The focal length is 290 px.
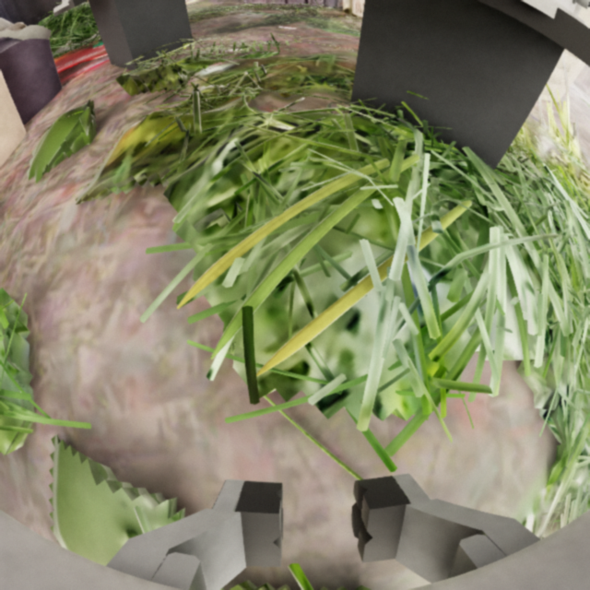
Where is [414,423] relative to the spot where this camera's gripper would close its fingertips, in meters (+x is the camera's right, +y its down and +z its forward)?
(0.056, 0.011, 0.068)

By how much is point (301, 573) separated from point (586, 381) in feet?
0.839

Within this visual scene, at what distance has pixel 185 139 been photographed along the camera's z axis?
0.759 feet

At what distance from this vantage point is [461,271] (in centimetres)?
13.2

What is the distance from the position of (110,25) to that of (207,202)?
1.820ft

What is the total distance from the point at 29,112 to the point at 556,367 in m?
0.904

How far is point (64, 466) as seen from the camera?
0.143 metres

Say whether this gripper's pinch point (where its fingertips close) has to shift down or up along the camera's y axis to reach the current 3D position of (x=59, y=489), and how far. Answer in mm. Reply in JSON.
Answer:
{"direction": "down", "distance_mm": 94}

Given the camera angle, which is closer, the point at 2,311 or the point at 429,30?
the point at 429,30

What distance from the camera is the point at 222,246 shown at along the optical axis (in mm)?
156

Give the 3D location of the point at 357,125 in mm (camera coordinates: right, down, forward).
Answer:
(49, -133, 200)

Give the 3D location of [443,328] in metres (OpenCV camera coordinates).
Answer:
(0.081, 0.018, 0.145)

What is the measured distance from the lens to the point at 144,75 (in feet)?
0.997

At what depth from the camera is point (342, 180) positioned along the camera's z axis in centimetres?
14.7

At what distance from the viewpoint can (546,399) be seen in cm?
15.4

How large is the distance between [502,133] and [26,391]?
0.425 meters

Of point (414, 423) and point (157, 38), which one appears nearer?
point (414, 423)

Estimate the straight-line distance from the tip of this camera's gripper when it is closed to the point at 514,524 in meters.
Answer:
0.051

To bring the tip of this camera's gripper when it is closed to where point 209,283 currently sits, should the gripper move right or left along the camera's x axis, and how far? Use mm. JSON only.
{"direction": "left", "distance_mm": 49}

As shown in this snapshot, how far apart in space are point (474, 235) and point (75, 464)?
0.991 feet

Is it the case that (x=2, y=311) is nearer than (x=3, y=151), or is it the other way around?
(x=2, y=311)

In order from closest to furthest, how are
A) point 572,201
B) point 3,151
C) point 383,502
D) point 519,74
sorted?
point 383,502 → point 519,74 → point 572,201 → point 3,151

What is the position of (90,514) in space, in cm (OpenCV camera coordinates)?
(-13.8, 14.9, 12.4)

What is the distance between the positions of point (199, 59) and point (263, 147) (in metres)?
0.362

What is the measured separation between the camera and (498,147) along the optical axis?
0.164m

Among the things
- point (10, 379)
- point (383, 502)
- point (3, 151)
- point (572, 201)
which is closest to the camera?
point (383, 502)

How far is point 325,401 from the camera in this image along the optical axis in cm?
13.8
